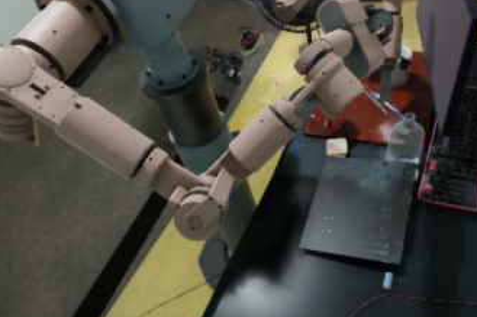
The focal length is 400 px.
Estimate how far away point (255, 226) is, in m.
1.07
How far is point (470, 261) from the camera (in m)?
0.93
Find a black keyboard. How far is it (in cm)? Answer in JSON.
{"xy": [466, 144], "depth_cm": 108.7}
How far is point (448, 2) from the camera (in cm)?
91.4
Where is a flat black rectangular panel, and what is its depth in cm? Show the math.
Pixel: (341, 212)
Edges: (314, 198), (408, 214)
Size in pixels = sqrt((408 - 314)^2 + (214 - 198)^2) = 95 px
Real size ≈ 24.1 cm
Distance = focal length * real size / size in pixels = 400 * 24.1 / 95 = 101.5 cm
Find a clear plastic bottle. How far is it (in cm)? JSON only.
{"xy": [403, 135], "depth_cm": 100.2}
